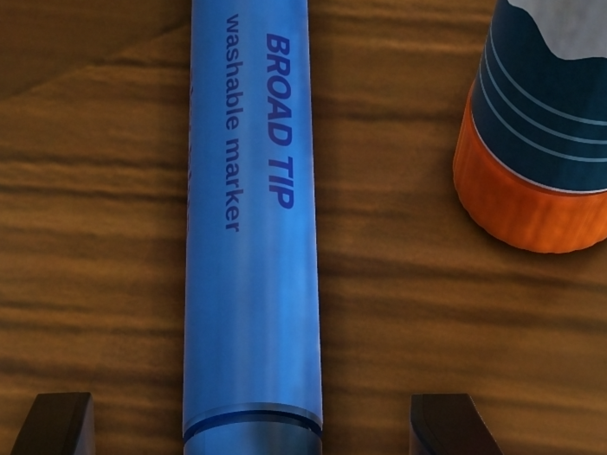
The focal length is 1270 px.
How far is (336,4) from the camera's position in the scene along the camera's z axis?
0.21 meters

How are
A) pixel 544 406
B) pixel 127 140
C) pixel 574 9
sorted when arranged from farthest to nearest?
pixel 127 140
pixel 544 406
pixel 574 9

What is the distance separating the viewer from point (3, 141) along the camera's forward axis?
19.7cm

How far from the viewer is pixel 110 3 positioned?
21.3 cm

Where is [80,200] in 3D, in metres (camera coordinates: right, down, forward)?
(-0.034, -0.004, 0.192)

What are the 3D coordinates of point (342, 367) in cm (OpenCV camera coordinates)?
(0.5, 2.0, 17.9)

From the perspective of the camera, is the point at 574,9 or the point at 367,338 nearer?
the point at 574,9

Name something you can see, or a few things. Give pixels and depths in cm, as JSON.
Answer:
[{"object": "blue marker", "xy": [259, 82], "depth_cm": 18.2}]

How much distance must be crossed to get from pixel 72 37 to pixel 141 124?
0.070ft

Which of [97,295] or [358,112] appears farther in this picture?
[358,112]

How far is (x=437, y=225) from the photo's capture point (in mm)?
193

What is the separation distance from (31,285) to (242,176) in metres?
0.04

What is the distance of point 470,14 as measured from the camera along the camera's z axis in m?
0.21

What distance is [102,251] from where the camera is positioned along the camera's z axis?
0.19 m

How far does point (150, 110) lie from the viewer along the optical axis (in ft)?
0.66

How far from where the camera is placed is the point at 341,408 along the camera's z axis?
176 mm

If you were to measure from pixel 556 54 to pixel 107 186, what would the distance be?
7.3 cm

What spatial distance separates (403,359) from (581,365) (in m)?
0.03
